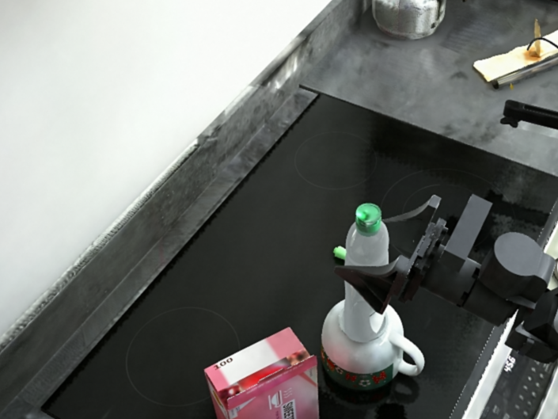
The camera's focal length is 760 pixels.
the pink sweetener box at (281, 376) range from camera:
927 mm
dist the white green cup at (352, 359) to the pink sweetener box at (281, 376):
153 mm
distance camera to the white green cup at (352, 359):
1044 mm
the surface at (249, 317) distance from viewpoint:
1186 mm
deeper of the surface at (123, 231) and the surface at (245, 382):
The surface at (123, 231)
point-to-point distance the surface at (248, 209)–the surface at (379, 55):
501 mm
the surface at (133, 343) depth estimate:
1168 mm
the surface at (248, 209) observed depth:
1336 mm
